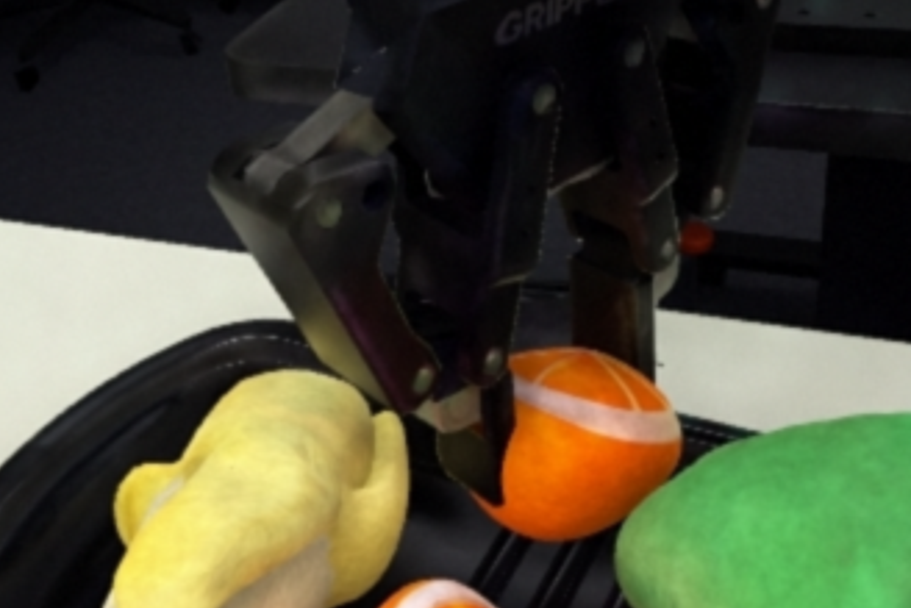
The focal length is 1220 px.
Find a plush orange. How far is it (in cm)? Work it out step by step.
Pixel: (584, 484)
Opposite edges: (559, 540), (608, 355)
Span in pixels = √((608 − 559)² + (540 − 355)²) = 191 px
True span ≈ 4.4 cm
Distance from the camera = focal length × true span / span in pixels = 1220 × 4.4 / 191 = 28.1 cm
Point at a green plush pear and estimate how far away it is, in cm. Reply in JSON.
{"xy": [890, 548], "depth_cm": 22.4}
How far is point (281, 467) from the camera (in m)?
0.27
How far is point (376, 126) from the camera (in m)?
0.22
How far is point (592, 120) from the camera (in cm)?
24.9
